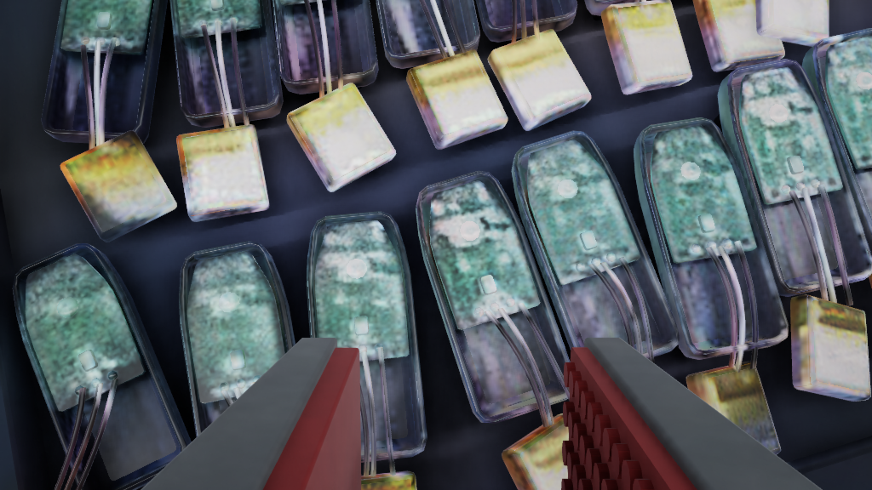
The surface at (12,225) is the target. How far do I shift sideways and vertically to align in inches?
3.6 to the left, 0.8 up
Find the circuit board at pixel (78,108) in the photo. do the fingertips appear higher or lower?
lower
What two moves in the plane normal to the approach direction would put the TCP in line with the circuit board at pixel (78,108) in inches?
3.0 to the left, 1.7 up
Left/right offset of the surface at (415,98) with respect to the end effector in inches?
0.3 to the left
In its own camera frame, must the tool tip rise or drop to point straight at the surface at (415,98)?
up
